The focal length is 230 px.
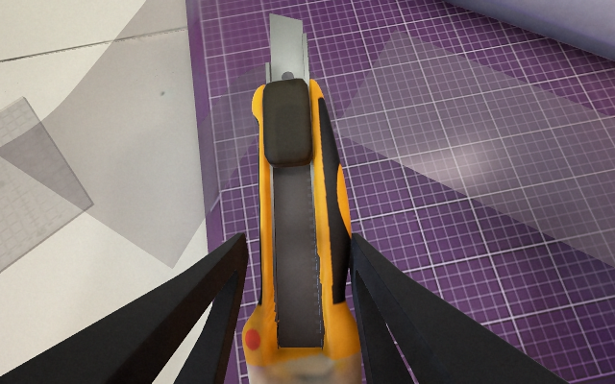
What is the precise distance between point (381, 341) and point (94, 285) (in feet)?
0.804

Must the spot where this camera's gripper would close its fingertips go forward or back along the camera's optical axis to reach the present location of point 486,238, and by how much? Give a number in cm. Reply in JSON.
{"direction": "forward", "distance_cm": 10.2}

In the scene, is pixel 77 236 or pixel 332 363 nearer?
pixel 332 363

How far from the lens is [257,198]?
0.692ft

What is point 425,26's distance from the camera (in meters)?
0.252

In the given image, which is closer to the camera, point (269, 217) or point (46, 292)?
point (269, 217)

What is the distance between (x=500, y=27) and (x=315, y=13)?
0.660 ft

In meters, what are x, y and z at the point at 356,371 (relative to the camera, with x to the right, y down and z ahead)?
(0.017, 0.063, 0.081)

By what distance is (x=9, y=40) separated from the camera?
26.1cm

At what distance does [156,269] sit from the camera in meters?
0.202

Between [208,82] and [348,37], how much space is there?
0.157 metres

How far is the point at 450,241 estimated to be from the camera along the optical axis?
0.654ft

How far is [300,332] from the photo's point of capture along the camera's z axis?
8.9 cm

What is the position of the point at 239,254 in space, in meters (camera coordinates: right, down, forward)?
(-0.026, 0.024, 0.088)

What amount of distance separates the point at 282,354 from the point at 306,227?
1.89 inches

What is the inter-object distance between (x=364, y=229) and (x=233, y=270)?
0.475 ft

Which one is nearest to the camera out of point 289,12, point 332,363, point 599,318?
point 332,363

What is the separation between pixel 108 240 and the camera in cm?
20.8

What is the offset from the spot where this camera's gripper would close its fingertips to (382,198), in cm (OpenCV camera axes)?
(7.2, -1.7, 11.1)

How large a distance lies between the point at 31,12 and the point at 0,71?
0.082 m

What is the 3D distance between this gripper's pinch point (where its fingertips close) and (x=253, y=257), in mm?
115

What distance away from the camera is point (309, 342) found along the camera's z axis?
88 millimetres

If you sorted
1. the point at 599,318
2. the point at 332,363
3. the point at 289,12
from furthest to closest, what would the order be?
the point at 289,12
the point at 599,318
the point at 332,363

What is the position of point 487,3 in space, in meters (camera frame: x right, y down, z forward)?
(0.178, -0.186, 0.227)

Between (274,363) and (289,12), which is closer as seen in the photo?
(274,363)

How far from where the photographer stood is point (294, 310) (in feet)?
0.297

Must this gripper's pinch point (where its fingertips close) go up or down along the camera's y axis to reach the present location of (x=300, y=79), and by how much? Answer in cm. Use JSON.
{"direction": "up", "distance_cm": 7.0}
